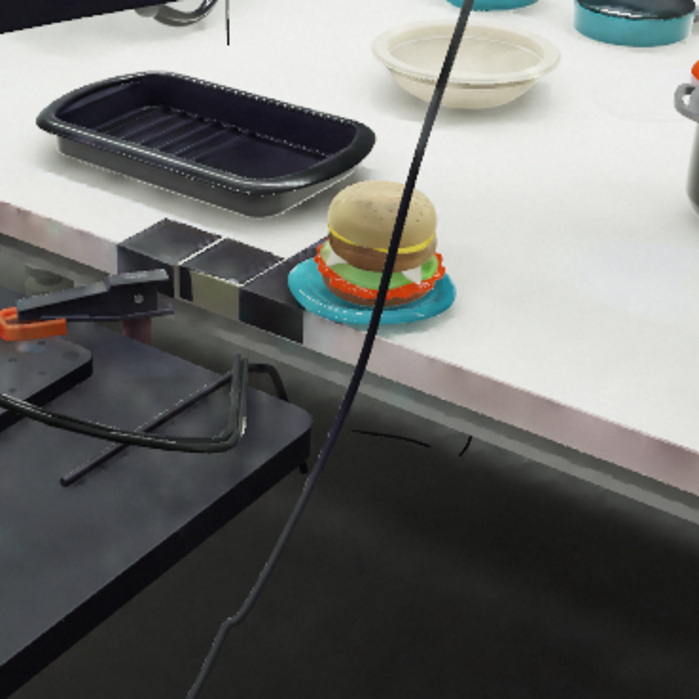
distance from the spot at pixel (472, 370) to the black baking tray located at (279, 154) (feet)	1
range to the spot at pixel (472, 370) (feet)	3
camera range to the teal frying pan located at (637, 35) (feet)	4
